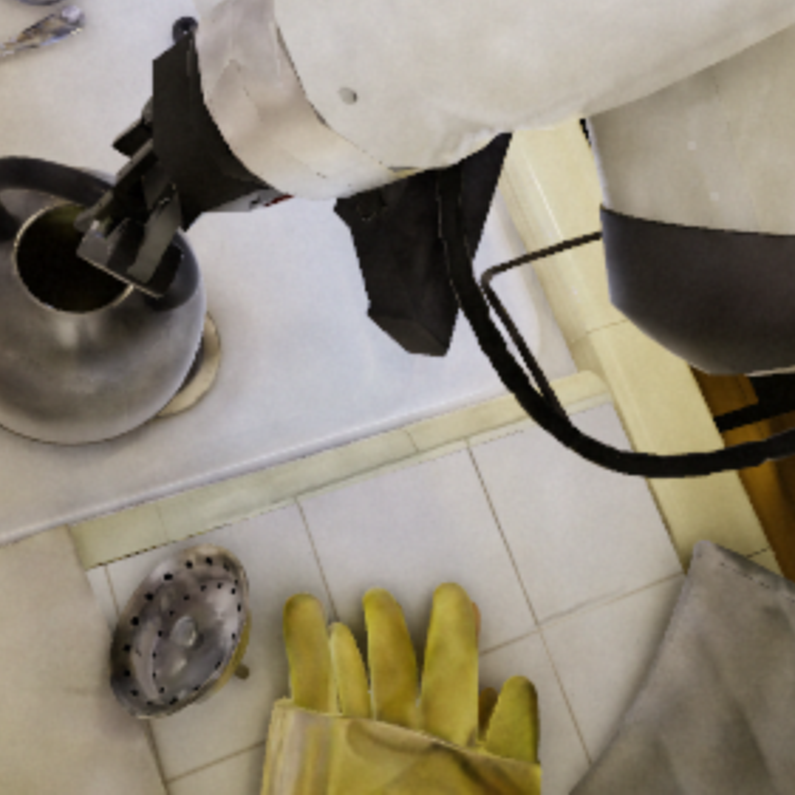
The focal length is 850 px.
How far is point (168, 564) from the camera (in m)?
0.439
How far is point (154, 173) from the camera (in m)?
0.353
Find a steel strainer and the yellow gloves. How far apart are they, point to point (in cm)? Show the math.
Steel strainer: pixel (182, 640), depth ≈ 40.5 cm
Yellow gloves: pixel (366, 731), depth ≈ 40.1 cm
Offset in the image plane ≈ 9.6 cm
Depth offset = 40.5 - 40.1 = 0.4 cm
Total distance = sqrt(offset in the image plane^2 + depth offset^2) = sqrt(9.6^2 + 0.4^2) = 9.6 cm
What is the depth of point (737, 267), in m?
0.228
